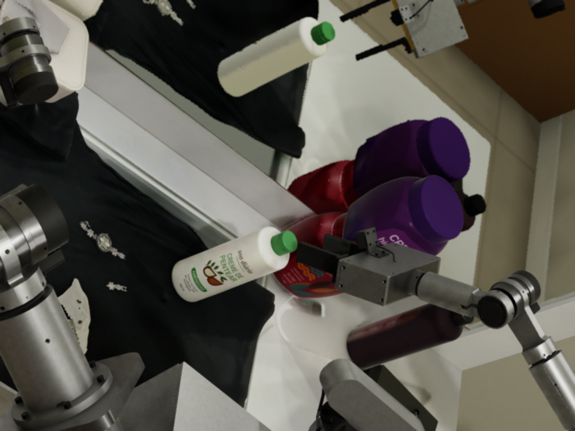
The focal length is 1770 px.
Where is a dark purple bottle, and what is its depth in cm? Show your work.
Position in the image: (384, 338)
Opposite edges: (397, 314), (410, 354)
Size in the image = √((410 - 397)² + (354 - 314)²) = 42 px
Real size ≈ 6.9 cm
Depth = focal length · real size / size in the image = 1770 · 6.9 / 42 = 290.8 cm
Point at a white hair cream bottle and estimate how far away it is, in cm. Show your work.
Position in the image: (232, 264)
Opposite edges: (221, 244), (237, 285)
Size in the image = √((237 - 221)² + (285 - 244)²) = 44 px
Real size ≈ 6.6 cm
Depth = focal length · real size / size in the image = 1770 · 6.6 / 44 = 265.5 cm
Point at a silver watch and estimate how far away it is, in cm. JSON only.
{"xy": [105, 247], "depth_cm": 258.6}
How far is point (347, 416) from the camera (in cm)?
190.9
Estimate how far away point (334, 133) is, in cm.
267.2
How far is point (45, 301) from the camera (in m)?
1.89
